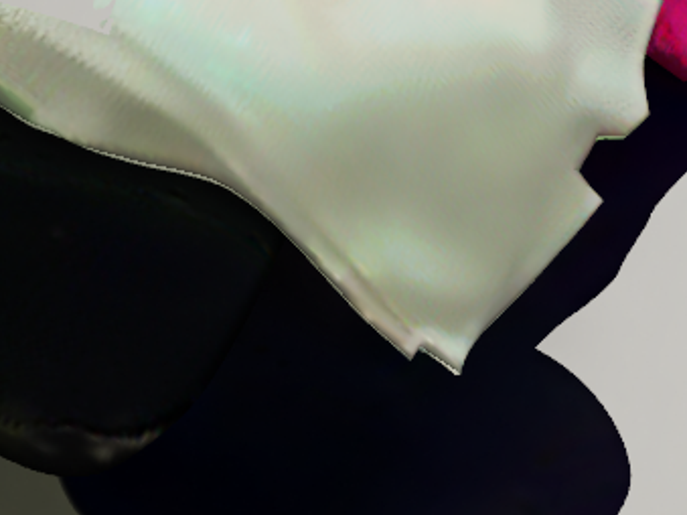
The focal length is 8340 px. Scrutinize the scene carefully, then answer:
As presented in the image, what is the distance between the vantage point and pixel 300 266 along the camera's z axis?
4401mm

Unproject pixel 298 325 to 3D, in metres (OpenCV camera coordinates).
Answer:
(-0.023, 0.036, 4.389)

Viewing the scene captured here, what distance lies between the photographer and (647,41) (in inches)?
173.09

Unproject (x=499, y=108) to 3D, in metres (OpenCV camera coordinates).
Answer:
(0.081, -0.077, 4.317)

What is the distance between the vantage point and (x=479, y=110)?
14.122 feet

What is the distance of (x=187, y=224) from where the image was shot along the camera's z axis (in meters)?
4.266

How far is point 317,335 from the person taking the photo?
4387 mm

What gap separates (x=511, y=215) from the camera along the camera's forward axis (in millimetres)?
4325

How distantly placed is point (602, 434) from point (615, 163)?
153mm

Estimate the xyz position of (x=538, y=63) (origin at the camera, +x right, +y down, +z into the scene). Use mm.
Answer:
(101, -101, 4342)

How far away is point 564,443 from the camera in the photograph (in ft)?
14.327

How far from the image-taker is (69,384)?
4.233 metres

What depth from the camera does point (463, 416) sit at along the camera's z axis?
172.11 inches
